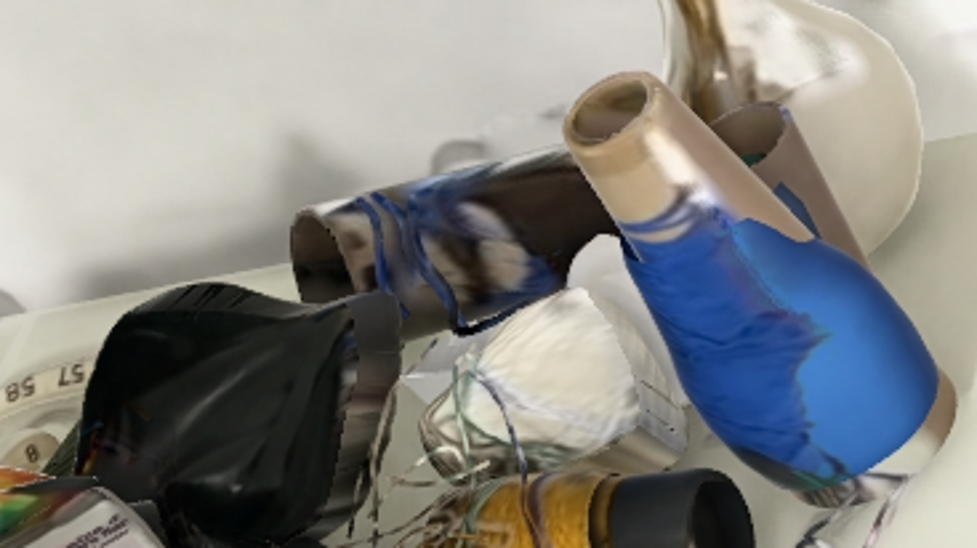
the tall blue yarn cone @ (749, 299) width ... 0.06 m.
